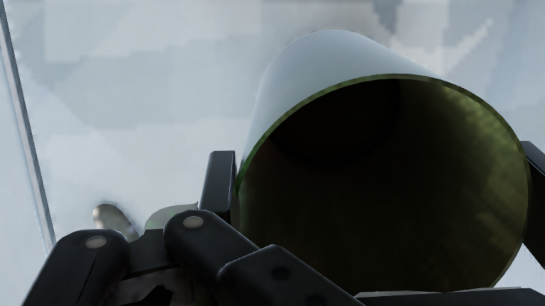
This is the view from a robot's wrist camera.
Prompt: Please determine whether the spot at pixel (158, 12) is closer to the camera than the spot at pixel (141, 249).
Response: No.

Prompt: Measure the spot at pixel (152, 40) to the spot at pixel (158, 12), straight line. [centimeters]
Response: 1.3cm.

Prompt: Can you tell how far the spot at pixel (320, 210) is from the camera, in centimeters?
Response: 21.7cm.

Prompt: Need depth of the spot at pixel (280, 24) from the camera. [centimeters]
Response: 25.4cm.

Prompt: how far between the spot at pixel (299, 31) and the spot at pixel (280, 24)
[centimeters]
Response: 0.9cm.

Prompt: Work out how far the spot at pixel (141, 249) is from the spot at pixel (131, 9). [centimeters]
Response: 15.8cm.

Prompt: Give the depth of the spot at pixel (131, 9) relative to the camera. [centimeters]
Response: 25.2cm.

